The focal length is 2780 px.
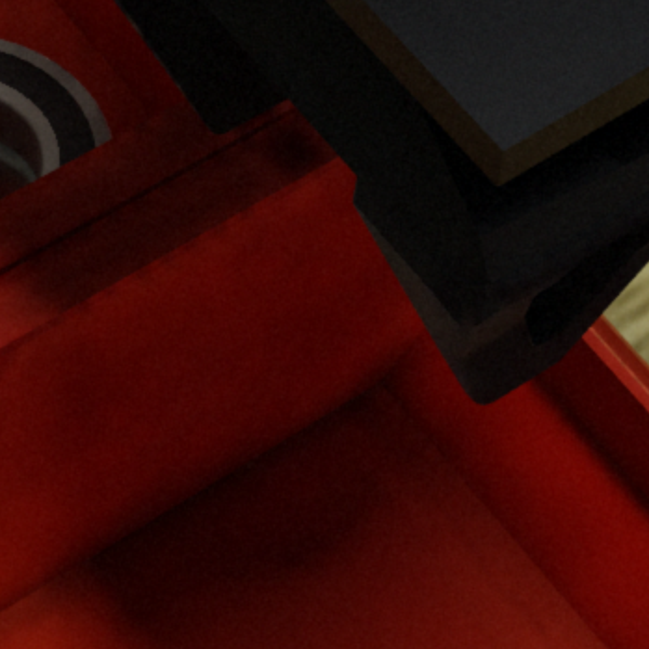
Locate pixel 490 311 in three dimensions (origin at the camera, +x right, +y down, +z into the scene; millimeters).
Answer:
(17, -1, 294)

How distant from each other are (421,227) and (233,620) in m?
0.17

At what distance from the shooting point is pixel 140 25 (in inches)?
14.14

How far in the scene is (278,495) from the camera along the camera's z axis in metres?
0.46

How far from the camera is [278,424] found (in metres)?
0.46

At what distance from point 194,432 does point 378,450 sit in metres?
0.04

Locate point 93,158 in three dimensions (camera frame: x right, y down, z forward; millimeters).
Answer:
(-34, -24, 409)

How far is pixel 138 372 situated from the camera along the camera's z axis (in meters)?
0.42

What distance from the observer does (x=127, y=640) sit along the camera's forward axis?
44.7 centimetres

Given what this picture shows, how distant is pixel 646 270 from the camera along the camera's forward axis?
49.5cm

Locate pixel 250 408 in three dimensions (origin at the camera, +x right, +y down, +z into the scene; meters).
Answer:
(-0.012, 0.014, 0.452)

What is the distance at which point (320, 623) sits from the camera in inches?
17.74

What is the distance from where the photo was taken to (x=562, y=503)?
1.498 feet

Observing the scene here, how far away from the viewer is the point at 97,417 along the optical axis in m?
0.42
